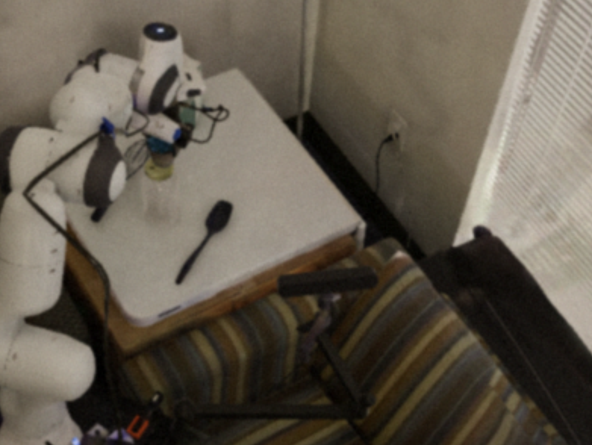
The z-distance from the camera to the surface at (459,427) is 2.3 m.
The segment joining the surface at (459,427) and the clear jar near (155,206) has a length of 0.8 m.
The dark spoon near (223,217) is at a depth of 2.6 m.
How much farther the surface at (439,186) is than the clear jar near (155,206) from the camera: 0.5 m.
The depth of the surface at (338,367) is 1.9 m.
Seen from the camera, the surface at (43,70) lies at a depth of 2.8 m.
